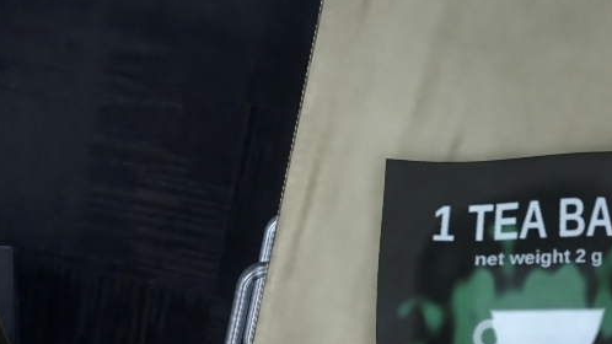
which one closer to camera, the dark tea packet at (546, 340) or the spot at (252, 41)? dark tea packet at (546, 340)
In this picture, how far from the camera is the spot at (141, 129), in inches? 41.8
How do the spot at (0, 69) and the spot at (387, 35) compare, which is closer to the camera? spot at (387, 35)
